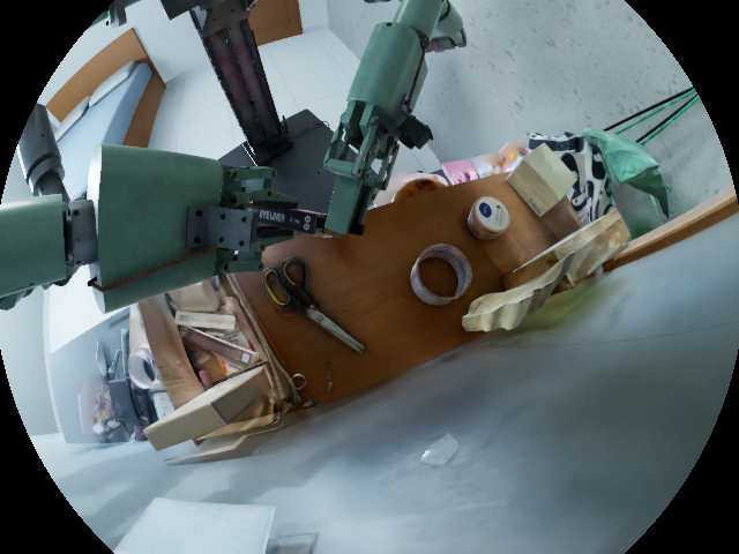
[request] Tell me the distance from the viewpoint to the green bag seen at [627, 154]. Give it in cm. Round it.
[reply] That's 27 cm.
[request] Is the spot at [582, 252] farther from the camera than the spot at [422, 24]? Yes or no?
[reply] yes
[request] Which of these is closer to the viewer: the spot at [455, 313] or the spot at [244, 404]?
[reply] That would be the spot at [244, 404].
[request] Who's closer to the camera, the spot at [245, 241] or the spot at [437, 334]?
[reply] That would be the spot at [245, 241].
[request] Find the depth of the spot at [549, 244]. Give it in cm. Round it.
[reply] Depth: 45 cm.
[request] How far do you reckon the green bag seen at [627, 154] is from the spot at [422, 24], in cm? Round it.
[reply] roughly 44 cm
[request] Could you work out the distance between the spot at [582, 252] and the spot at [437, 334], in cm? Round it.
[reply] Estimated: 26 cm.
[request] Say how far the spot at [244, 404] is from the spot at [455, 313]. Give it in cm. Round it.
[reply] Somewhere around 33 cm.
